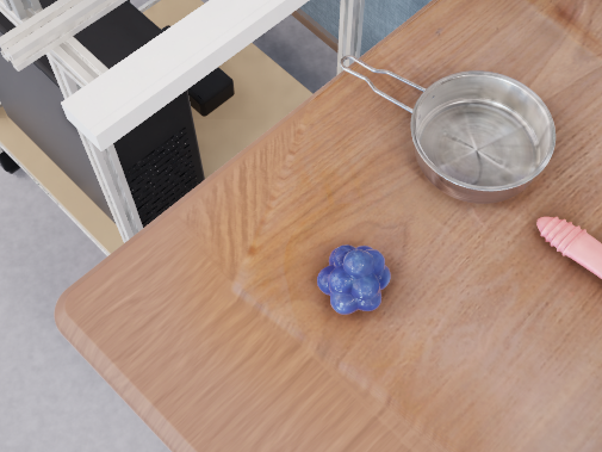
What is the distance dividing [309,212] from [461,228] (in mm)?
104

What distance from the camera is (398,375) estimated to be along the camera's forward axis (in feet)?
1.748

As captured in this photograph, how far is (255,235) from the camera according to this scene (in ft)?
1.904

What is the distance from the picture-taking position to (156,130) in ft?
3.165

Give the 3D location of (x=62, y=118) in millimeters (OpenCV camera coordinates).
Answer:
(-257, -116, 949)

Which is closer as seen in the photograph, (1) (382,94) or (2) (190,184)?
(1) (382,94)

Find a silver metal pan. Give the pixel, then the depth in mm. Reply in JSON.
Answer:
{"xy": [483, 146], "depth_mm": 610}

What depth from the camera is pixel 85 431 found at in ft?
3.803

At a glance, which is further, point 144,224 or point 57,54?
point 144,224

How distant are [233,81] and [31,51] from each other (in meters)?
0.549

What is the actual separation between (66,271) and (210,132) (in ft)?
0.975

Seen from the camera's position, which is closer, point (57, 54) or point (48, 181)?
point (57, 54)

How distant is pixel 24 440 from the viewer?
1155 millimetres

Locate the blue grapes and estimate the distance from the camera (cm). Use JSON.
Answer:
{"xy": [359, 282], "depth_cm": 53.2}

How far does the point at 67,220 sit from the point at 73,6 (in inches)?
26.73

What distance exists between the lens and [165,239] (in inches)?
22.84

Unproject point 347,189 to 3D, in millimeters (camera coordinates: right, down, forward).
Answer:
(32, -26, 596)

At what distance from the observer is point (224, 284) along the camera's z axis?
1.850 feet

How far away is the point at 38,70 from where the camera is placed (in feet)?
2.910
